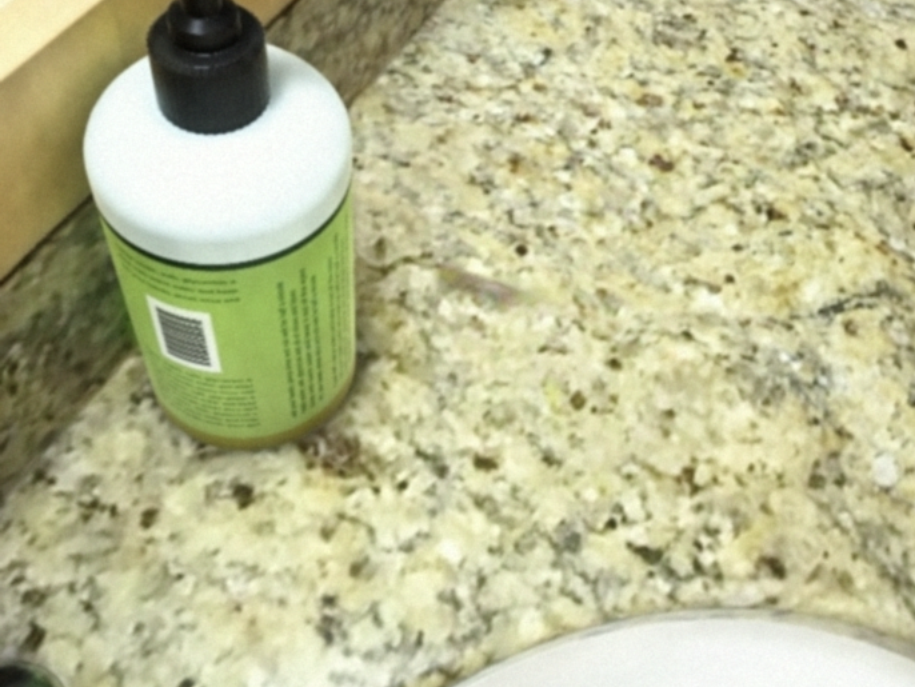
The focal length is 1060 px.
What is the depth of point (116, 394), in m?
0.346
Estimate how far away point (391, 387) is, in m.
0.359
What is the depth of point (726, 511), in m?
0.344
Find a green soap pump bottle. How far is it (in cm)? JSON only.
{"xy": [235, 238], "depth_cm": 25.3}
